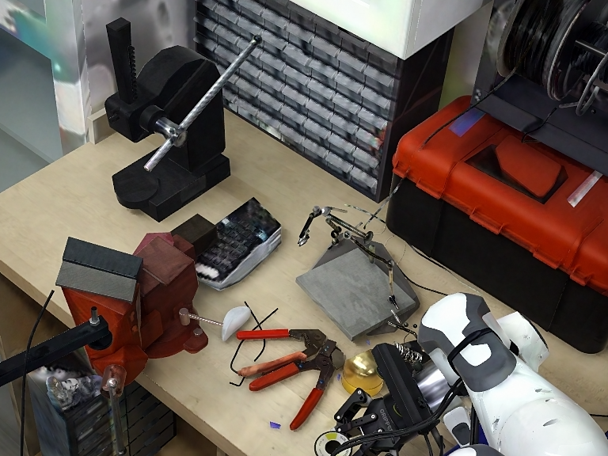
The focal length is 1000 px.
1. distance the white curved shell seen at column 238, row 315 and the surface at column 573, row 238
2 feet
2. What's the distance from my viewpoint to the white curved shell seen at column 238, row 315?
5 feet
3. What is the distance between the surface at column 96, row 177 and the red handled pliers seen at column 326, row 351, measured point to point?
2 feet
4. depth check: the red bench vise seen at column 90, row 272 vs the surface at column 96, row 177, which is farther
the surface at column 96, row 177
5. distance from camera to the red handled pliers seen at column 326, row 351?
5 feet
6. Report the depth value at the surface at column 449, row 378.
4 feet
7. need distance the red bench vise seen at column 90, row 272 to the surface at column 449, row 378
2 feet
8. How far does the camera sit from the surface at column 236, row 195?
6 feet
